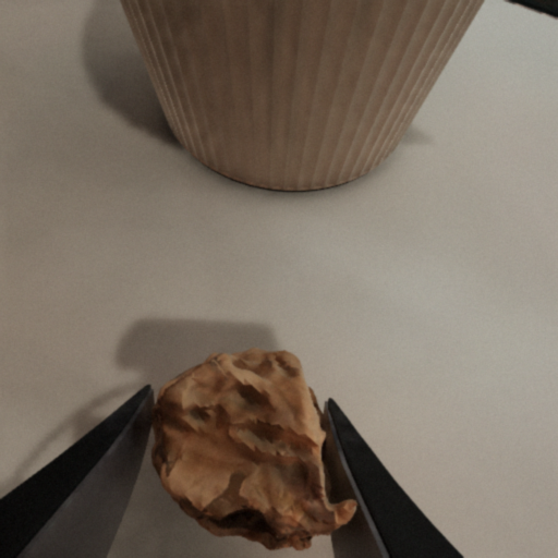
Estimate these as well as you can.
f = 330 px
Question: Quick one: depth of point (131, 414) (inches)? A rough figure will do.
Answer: approximately 3 in

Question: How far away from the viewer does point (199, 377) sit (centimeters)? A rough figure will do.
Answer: approximately 7 cm

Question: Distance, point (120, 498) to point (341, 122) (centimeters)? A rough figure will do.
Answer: approximately 18 cm

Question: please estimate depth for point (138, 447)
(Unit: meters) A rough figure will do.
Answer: approximately 0.09 m

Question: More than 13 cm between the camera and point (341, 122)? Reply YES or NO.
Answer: YES

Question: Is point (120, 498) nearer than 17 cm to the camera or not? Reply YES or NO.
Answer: YES

